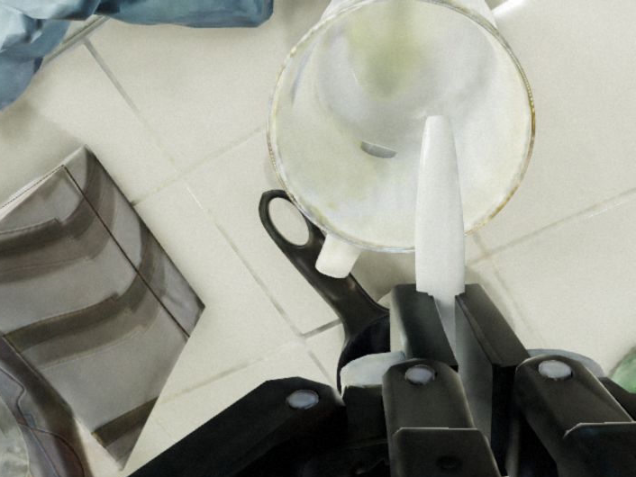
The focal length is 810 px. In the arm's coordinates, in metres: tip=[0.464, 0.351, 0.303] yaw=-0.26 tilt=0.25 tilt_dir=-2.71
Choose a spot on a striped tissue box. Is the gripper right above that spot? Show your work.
Striped tissue box: pixel (82, 320)
Going straight down, the gripper lands at: (446, 58)
Offset right in the picture ≈ -0.149 m
Offset up in the picture ≈ -0.093 m
Picture right, in the arm's axes = (cos(yaw), sin(yaw)) = (cos(-0.26), sin(-0.26)) = (0.966, -0.257)
Picture up, in the arm's axes = (-sin(yaw), cos(yaw)) = (0.257, 0.966)
Move = offset right × picture right + offset up × picture up = -0.149 × (0.966, -0.257) + (-0.093) × (0.257, 0.966) = (-0.168, -0.052) m
Goal = tip + move = (0.464, 0.351) + (-0.168, -0.052) = (0.296, 0.299) m
Distance to move = √((-0.168)² + (-0.052)²) = 0.176 m
Lined up (within 0.02 m)? 0.176 ≥ 0.02, so no
